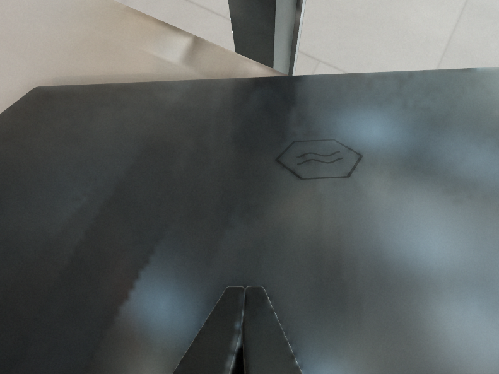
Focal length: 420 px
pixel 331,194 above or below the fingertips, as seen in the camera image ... above
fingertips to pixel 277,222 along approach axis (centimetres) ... 5
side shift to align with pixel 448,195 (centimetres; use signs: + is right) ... 8
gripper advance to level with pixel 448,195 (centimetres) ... 7
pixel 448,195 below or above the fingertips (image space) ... above
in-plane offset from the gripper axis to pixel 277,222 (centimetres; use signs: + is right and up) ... 1, -2
